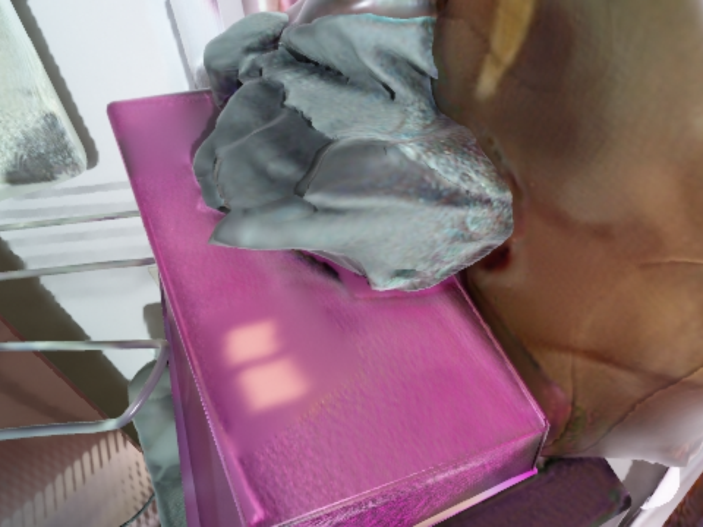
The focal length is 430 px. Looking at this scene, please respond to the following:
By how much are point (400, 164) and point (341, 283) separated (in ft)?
0.21

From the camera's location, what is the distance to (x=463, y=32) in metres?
0.17

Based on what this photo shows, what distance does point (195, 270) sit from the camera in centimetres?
18.4

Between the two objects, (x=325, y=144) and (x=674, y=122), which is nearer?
(x=674, y=122)

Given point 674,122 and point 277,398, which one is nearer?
point 674,122

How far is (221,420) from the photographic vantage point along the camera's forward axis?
150mm

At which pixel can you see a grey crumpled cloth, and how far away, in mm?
[347, 113], 174 mm

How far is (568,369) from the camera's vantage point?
18.6 cm

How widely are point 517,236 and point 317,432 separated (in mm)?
118

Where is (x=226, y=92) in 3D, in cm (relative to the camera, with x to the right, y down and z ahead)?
(-6.3, -8.5, 21.2)

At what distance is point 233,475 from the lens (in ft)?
0.46

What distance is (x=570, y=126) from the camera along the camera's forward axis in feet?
0.48

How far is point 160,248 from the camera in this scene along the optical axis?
188 mm

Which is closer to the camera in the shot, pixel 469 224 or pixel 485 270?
pixel 469 224

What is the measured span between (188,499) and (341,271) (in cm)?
12.2

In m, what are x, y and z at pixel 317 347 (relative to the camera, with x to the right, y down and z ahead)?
(-0.014, 0.034, 0.173)

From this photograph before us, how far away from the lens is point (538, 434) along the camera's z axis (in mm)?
181

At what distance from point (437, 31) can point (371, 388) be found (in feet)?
0.48
